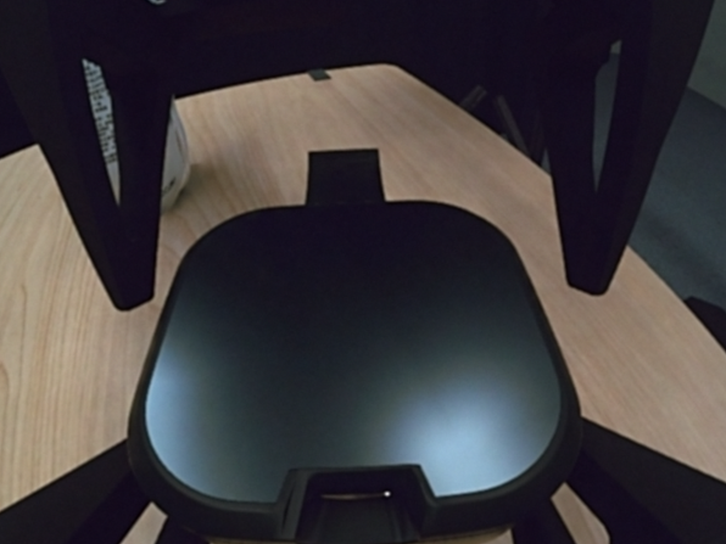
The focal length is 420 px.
how far away is point column 381, row 132 from the camera in this shot
Reply in plain English.
From the viewpoint of this photo, point column 381, row 132 is 322 millimetres away.
what depth is the jar near column 403, row 358 at
Reply in plain English.
By my estimate, the jar near column 403, row 358 is 63 millimetres from the camera.
Tell me the distance from the viewpoint to point column 224, row 105. Reply in plain English.
From the lens, point column 224, row 105 is about 385 millimetres away.
